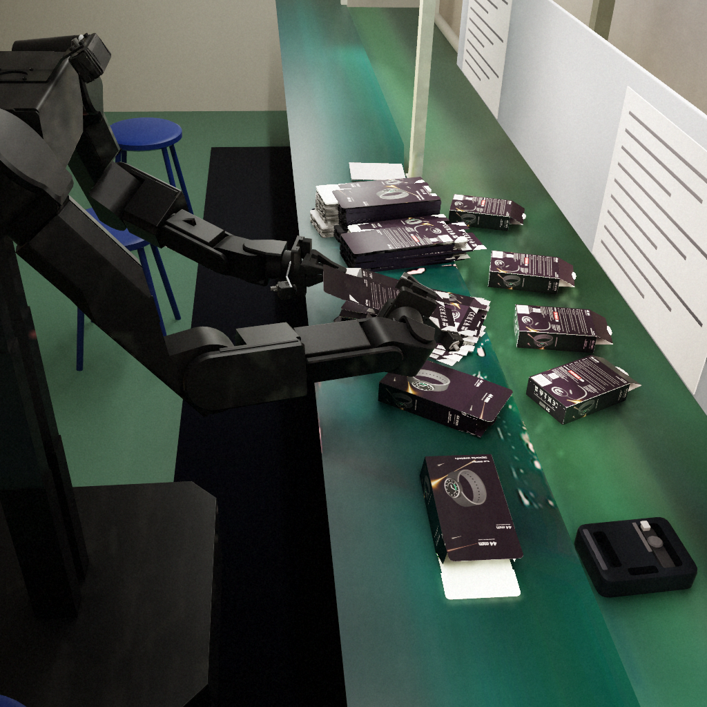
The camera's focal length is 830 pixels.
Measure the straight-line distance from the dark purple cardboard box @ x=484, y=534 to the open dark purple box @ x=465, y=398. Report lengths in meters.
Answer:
0.30 m
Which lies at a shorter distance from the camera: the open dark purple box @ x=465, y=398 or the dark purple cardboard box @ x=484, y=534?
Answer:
The dark purple cardboard box
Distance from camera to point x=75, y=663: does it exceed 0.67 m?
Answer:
Yes
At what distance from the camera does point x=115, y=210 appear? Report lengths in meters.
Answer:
1.61 m
